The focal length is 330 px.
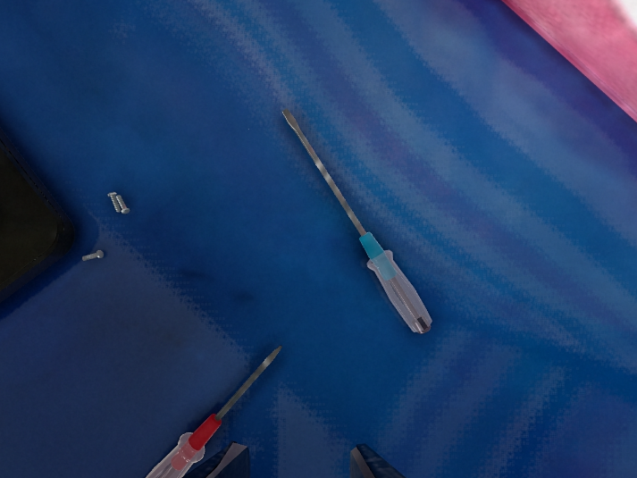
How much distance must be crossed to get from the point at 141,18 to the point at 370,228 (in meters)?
0.16

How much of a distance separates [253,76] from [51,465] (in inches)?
8.61

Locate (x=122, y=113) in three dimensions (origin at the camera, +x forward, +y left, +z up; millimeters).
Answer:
(168, 102, 65)

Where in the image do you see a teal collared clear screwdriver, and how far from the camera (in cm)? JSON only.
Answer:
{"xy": [392, 272], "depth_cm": 16.1}

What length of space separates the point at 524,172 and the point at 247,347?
0.563 ft

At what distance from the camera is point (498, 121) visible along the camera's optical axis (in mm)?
179

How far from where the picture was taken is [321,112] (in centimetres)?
17.4

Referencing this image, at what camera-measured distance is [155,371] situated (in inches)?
6.49

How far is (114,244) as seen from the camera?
16.6 cm

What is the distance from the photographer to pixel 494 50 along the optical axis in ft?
0.59

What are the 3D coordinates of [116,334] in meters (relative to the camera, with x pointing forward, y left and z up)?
(0.164, 0.101, -0.048)

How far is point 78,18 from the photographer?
0.552ft

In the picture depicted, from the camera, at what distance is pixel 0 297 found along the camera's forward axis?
153 millimetres

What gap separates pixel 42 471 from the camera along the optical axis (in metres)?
0.16

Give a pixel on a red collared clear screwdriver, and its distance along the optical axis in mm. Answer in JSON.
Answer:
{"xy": [166, 475], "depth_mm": 152}

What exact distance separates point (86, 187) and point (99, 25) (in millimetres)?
86
